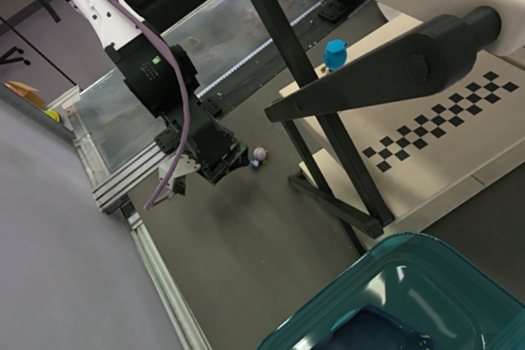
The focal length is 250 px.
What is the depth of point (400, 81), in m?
0.106
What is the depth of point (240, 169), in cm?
61.6
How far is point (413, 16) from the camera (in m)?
0.114
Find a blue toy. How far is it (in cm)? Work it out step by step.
Location: (334, 48)
Edge pixels: (323, 55), (346, 59)
Apparent size = √((346 - 323)² + (59 - 55)²) = 23 px
Real size ≈ 3.1 cm
Distance = focal length · real size / apparent size = 250 · 3.1 / 23 = 33.7 cm
